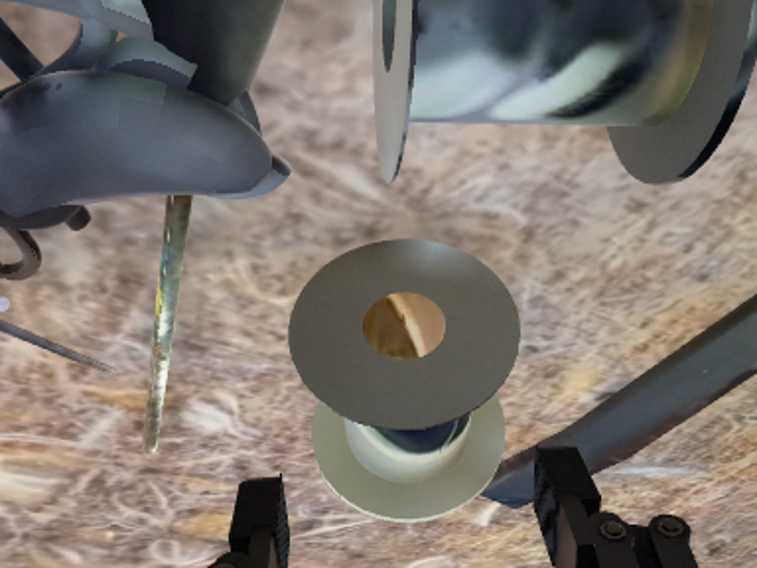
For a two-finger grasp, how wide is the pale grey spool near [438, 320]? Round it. Somewhere near 2 inches.
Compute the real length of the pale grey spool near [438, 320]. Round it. About 3 inches.
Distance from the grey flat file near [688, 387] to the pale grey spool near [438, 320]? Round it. Estimated: 4 inches.
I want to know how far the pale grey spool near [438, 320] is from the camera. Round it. Maybe 7 inches.
